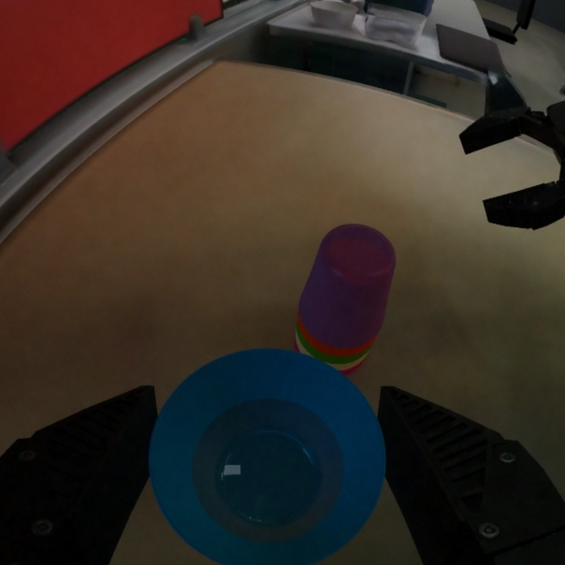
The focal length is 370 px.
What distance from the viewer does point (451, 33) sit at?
1014 mm

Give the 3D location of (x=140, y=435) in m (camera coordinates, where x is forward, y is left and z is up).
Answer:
(0.103, 0.043, -0.048)

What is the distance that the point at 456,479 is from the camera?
0.072 m

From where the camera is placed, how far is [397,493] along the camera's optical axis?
0.097 m

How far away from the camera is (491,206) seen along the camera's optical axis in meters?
0.296

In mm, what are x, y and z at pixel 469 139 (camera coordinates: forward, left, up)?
(365, -214, 160)

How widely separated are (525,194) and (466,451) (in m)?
0.289

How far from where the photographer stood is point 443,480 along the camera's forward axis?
71 millimetres

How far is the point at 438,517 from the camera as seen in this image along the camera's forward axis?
0.223 ft

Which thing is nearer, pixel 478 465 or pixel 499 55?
pixel 478 465

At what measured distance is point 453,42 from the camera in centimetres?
94.1

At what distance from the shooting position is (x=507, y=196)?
0.954 feet

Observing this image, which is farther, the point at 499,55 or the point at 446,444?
the point at 499,55

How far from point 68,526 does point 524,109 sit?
48.4cm

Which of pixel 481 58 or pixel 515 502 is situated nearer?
pixel 515 502

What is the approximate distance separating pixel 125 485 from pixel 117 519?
11mm

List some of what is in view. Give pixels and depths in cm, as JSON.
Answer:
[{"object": "blue cup", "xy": [280, 499], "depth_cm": 13.5}, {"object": "purple cup", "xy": [340, 285], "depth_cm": 25.4}]
